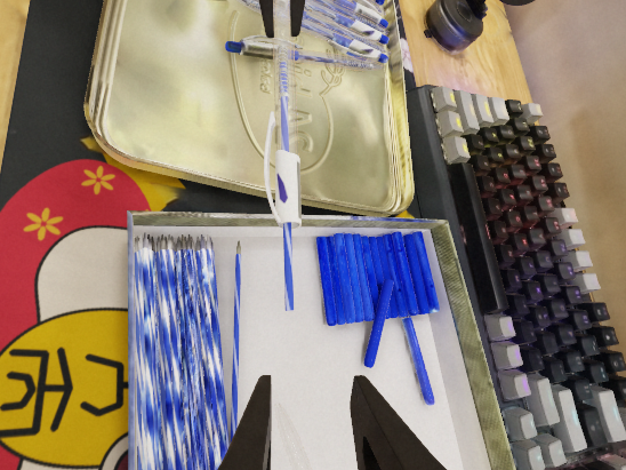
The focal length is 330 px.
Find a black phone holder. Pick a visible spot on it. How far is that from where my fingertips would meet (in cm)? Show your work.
Where the fingertips would meet: at (311, 389), depth ≈ 9.8 cm
Black phone holder: at (444, 24), depth ≈ 33.5 cm
Ahead = object depth − fingertip depth = 33.5 − 9.8 = 23.7 cm
Right of the fingertips ≈ 15.9 cm
Down from the fingertips ≈ -26.6 cm
Distance = √(ahead² + right² + down²) = √(23.7² + 15.9² + (-26.6)²) = 39.0 cm
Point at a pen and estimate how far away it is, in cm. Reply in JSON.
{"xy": [288, 177], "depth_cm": 12.6}
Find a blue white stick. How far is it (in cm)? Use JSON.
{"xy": [146, 328], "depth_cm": 15.6}
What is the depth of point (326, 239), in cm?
21.4
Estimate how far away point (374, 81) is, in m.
0.286
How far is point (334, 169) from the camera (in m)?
0.241
